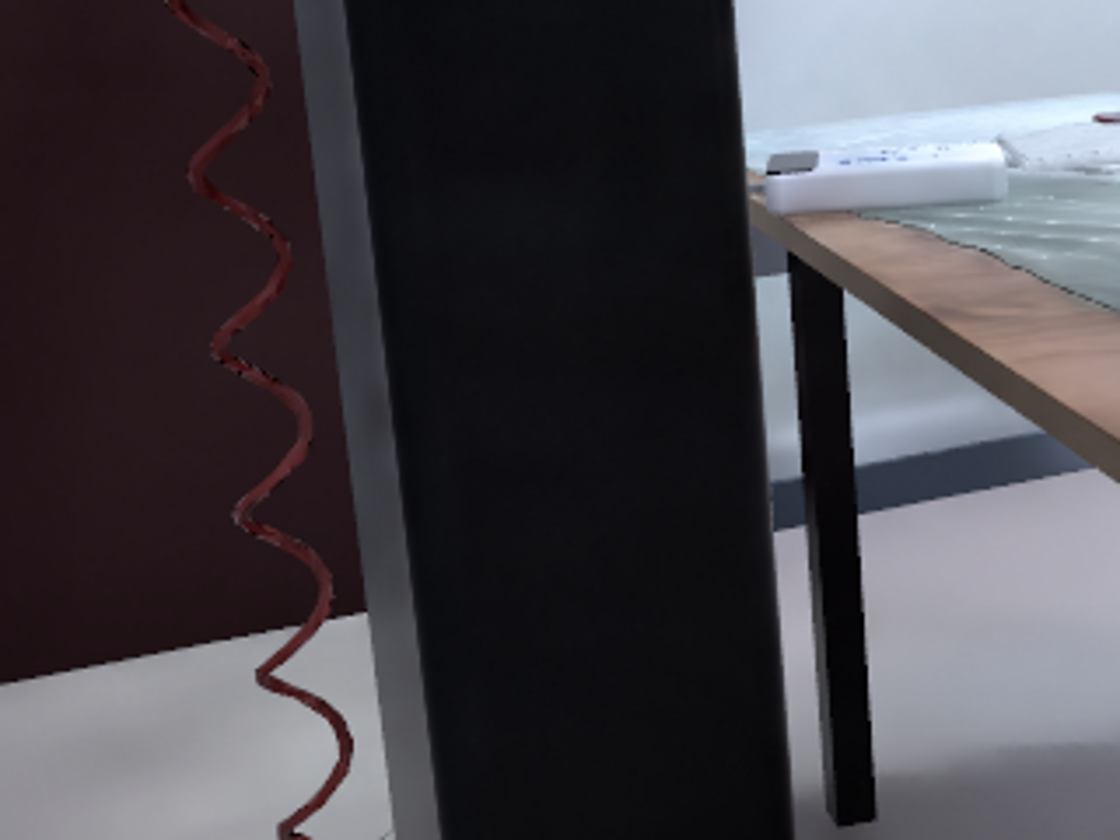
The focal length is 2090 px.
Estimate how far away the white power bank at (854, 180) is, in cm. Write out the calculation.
Real size ≈ 14.6 cm
Opposite edges: (765, 185), (1007, 173)
Size in pixels = √((1007 - 765)² + (185 - 173)²) = 242 px
Depth = focal length × real size / size in pixels = 2090 × 14.6 / 242 = 126.1 cm
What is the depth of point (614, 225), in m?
0.843
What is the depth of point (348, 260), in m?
0.882
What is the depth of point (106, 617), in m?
2.000
